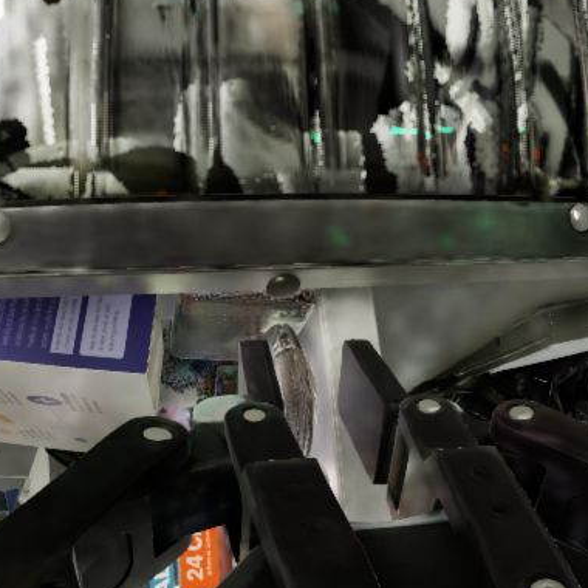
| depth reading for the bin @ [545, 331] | 30.2 cm |
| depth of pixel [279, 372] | 17.8 cm |
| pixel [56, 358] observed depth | 16.0 cm |
